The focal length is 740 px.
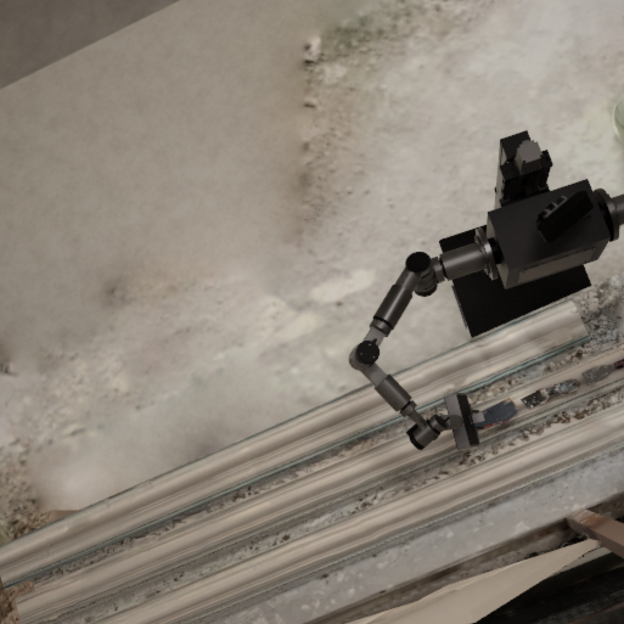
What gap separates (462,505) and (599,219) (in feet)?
3.113

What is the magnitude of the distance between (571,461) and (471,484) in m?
0.310

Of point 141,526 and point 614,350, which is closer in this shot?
point 614,350

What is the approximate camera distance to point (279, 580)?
2.341 m

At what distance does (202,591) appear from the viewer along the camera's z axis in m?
2.377

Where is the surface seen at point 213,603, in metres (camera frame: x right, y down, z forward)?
(-0.313, 0.928, 2.365)

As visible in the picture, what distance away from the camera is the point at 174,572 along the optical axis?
7.972 feet

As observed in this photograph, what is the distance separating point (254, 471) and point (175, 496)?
28.2cm

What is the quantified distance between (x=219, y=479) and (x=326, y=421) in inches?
15.97

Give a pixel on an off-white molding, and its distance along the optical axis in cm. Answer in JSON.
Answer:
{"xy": [111, 572], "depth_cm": 246.2}

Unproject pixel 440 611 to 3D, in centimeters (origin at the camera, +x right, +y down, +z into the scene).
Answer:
(26.4, 61.3, 151.0)

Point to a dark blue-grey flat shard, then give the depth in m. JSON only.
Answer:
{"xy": [493, 417], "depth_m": 2.276}

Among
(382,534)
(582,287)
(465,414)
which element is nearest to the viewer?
(465,414)

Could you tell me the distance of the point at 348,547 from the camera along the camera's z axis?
2314mm

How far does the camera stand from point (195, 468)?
247.8 cm

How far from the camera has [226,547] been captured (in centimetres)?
241.0

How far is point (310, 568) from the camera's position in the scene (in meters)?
2.328

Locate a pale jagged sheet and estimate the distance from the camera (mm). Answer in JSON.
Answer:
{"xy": [505, 582], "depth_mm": 1548}

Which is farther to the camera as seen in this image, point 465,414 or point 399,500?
point 399,500

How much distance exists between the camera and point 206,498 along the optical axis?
2453 mm
